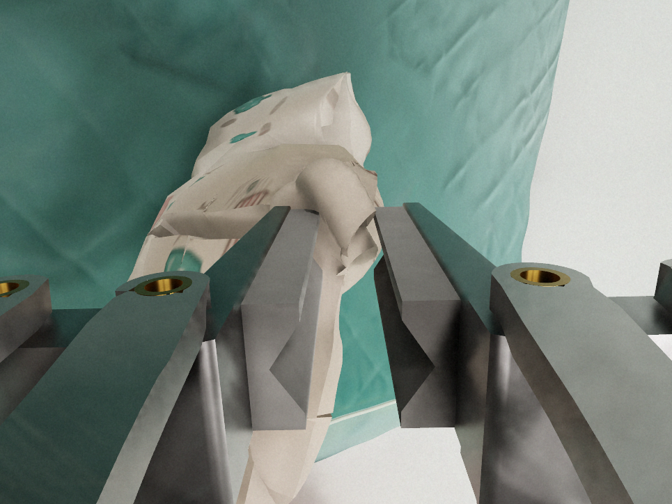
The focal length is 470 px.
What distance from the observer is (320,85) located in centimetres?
20.1

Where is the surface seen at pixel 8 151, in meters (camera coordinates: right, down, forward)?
(-0.138, -0.043, 0.201)

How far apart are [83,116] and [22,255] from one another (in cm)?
6.8

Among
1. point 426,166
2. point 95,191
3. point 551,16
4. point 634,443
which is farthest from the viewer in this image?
point 551,16

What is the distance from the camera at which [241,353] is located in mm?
61

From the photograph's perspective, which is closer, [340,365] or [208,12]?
[340,365]

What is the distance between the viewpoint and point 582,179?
0.512 m

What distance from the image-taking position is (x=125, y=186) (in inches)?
9.22

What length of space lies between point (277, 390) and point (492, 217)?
427 mm

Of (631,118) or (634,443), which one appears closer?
(634,443)

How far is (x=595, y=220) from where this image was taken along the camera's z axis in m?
0.501

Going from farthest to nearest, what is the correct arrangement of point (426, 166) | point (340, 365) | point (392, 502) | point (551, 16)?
point (392, 502) > point (551, 16) > point (426, 166) > point (340, 365)

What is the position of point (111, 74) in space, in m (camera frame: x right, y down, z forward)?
(-0.104, -0.082, 0.219)

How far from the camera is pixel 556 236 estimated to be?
0.532 m

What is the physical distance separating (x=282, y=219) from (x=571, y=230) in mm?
495

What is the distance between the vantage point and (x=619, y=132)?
485mm

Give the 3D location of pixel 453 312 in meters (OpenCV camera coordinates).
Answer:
(0.015, 0.008, 0.061)

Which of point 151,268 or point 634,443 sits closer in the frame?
point 634,443

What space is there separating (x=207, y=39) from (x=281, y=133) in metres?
0.095

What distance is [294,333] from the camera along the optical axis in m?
0.081

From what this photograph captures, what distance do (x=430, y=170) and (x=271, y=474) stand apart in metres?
0.303

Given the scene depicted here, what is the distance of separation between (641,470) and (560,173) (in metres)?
0.566

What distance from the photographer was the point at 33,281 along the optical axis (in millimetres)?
54
